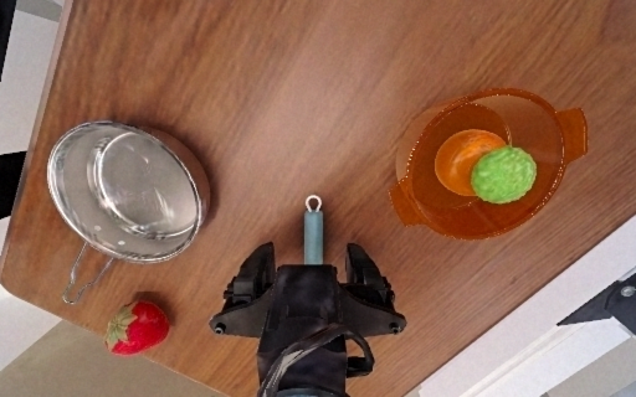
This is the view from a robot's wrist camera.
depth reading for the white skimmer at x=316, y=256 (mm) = 185
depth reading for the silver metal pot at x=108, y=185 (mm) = 188
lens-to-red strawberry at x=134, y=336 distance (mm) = 193
